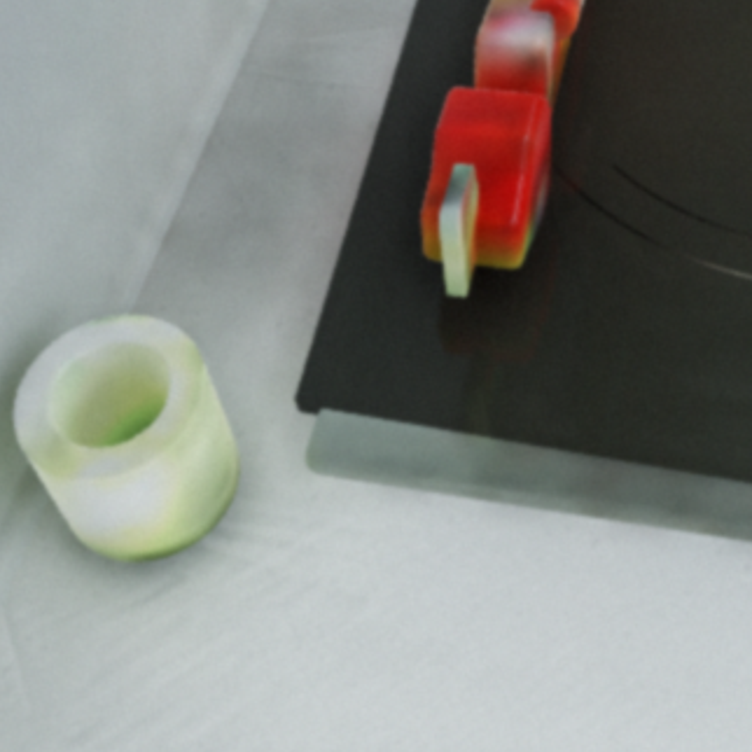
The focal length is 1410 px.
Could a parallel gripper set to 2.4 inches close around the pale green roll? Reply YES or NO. YES.
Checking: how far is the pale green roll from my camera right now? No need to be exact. Roughly 13 inches.
